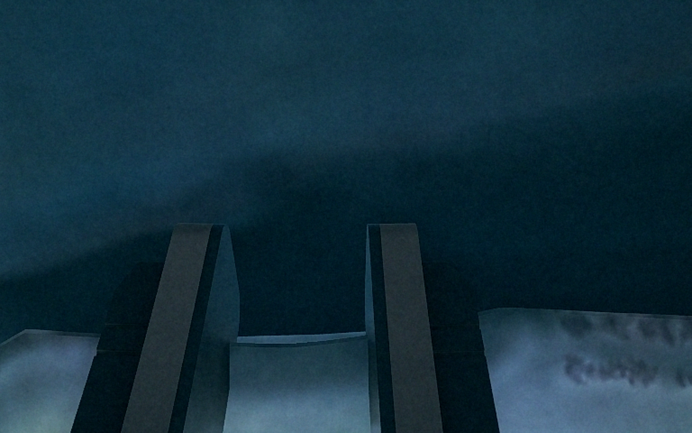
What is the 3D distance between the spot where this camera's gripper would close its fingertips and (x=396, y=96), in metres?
0.03

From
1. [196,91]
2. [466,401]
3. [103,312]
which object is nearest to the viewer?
[466,401]

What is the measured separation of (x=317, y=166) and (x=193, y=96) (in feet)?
0.07

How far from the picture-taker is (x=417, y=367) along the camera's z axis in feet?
0.28

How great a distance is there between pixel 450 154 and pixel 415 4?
1.07 inches

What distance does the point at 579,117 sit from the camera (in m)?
0.11

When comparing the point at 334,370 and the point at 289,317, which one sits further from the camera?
the point at 289,317

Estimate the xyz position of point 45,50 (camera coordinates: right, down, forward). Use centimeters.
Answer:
(-4.1, -2.3, 10.2)

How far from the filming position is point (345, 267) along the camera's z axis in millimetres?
136

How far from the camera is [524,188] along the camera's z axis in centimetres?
12.2

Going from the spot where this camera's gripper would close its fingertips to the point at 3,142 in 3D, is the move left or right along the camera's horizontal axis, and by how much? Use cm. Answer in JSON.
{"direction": "left", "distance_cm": 4.5}

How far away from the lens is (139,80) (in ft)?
0.35

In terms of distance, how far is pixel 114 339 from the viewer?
0.09 m

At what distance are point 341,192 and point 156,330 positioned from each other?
43mm

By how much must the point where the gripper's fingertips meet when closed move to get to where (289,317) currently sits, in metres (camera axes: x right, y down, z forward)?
(-0.004, 0.008, 0.041)

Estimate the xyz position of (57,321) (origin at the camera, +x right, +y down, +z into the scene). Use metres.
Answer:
(-0.057, 0.021, 0.149)

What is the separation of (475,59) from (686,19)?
28 millimetres

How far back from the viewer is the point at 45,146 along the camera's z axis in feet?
0.38

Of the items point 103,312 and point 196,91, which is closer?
point 196,91

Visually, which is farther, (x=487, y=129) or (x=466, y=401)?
(x=487, y=129)

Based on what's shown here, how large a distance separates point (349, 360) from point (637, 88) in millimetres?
57

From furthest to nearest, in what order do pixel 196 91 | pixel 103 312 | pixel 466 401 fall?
pixel 103 312
pixel 196 91
pixel 466 401

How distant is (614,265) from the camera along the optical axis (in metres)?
0.14

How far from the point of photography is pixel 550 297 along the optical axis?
0.14m

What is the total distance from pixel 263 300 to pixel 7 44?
0.07 meters

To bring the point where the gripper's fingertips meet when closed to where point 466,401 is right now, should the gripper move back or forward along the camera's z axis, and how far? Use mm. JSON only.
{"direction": "back", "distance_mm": 19}

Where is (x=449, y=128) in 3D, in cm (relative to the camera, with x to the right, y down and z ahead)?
(1.5, -1.3, 11.3)
